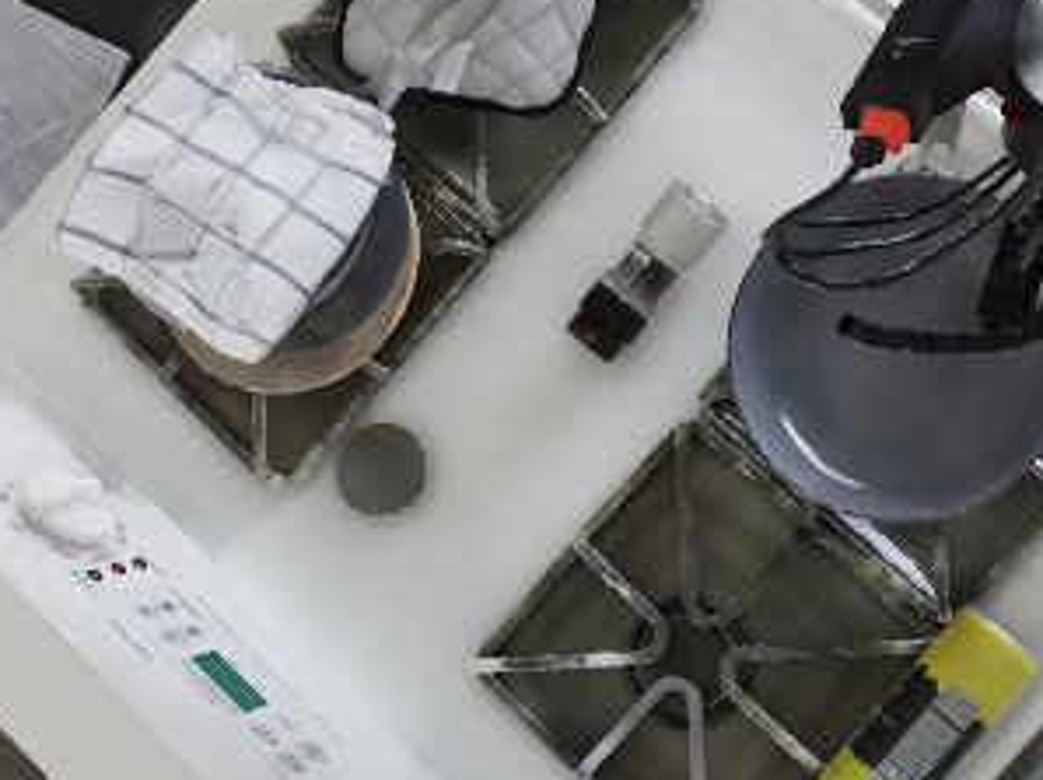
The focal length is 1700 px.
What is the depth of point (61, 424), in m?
1.01
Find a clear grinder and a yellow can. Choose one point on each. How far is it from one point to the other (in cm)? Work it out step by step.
Clear grinder: at (684, 236), depth ≈ 105.7 cm
Yellow can: at (978, 676), depth ≈ 97.1 cm
Offset across the image ≈ 31.4 cm
Depth offset = 105.7 - 97.1 = 8.6 cm
Total distance = √(offset across the image² + depth offset²) = √(31.4² + 8.6²) = 32.6 cm
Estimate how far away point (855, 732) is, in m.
1.03
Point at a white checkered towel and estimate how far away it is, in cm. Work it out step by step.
Position in the image: (225, 141)
Opposite edges: (115, 112), (339, 256)
Size in pixels = √((339 - 115)² + (256 - 112)²) = 266 px
Physical size ≈ 15.2 cm
Distance = focal length × physical size / size in pixels = 1700 × 15.2 / 266 = 97.1 cm
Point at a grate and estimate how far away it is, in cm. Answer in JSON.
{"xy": [264, 473], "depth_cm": 110.4}
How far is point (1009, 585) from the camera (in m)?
1.03
